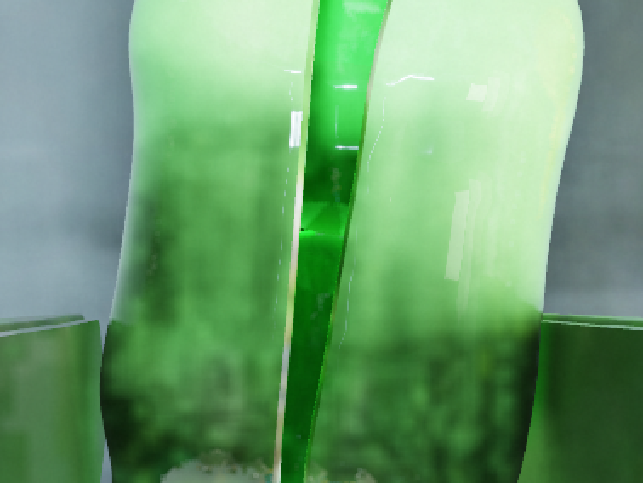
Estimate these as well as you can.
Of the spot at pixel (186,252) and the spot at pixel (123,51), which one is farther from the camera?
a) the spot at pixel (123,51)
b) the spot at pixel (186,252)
a
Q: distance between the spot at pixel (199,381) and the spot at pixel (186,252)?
0.9 centimeters
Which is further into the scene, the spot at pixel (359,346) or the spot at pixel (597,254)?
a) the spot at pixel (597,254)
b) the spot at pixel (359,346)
a
